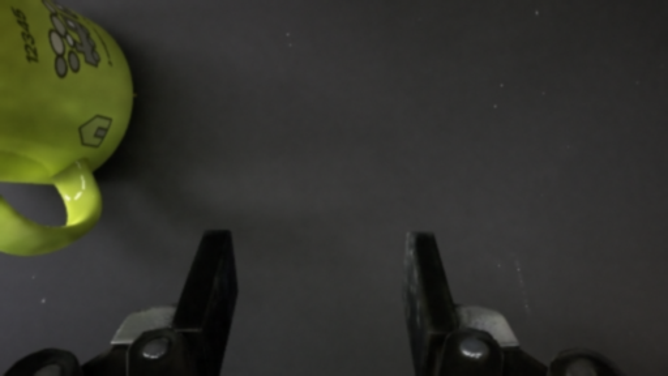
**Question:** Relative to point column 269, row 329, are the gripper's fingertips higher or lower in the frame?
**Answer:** Higher.

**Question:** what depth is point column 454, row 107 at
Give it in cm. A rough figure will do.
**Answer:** 24cm.

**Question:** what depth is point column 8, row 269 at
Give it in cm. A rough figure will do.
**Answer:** 28cm.

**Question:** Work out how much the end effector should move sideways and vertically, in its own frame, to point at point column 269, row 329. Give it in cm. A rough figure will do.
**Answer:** Left by 3cm / down by 9cm.

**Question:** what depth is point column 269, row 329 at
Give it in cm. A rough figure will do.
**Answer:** 25cm.

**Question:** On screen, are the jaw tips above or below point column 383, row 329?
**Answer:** Above.

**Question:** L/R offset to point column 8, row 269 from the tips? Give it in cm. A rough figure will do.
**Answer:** Left by 16cm.

